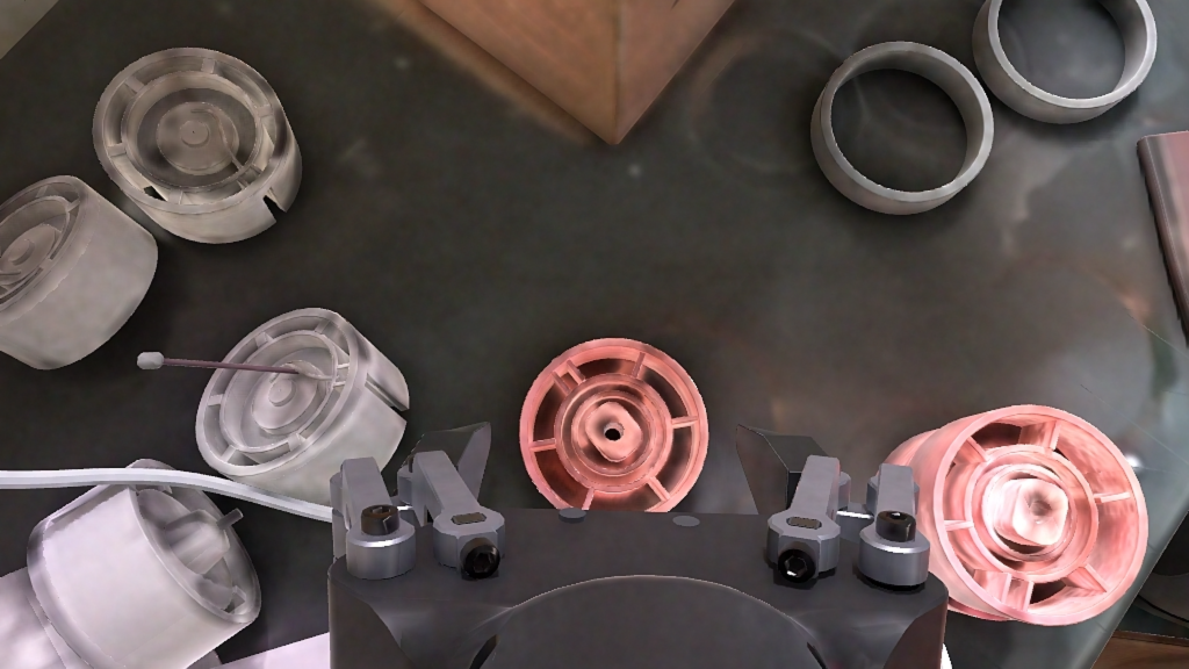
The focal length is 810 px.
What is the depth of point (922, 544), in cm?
11.8
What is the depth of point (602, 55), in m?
0.214
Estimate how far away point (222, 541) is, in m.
0.218
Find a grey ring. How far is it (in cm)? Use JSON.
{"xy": [847, 184], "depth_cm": 26.5}
